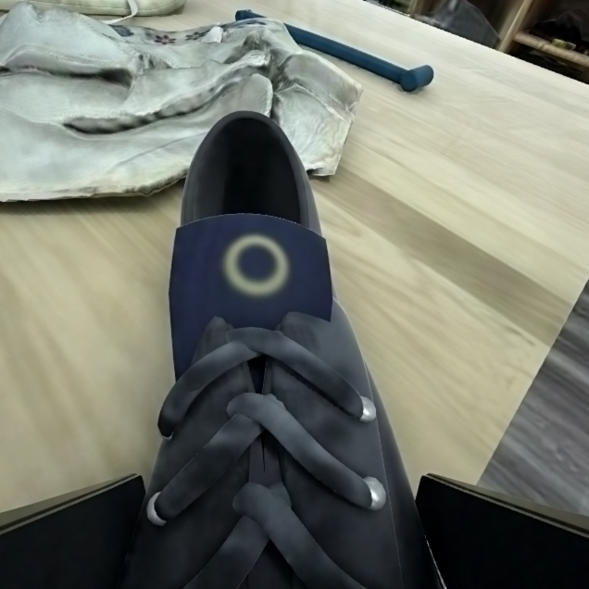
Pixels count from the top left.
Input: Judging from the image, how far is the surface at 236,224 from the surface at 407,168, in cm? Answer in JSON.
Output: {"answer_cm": 23.0}
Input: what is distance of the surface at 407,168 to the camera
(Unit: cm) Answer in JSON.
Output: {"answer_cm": 28.4}
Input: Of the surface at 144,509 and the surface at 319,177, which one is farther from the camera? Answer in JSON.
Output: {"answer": "surface at 319,177"}
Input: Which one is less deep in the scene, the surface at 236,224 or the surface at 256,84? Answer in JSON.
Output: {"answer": "surface at 236,224"}
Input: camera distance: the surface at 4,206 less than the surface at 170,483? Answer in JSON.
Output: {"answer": false}
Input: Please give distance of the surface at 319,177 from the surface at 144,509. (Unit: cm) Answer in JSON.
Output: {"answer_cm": 22.4}
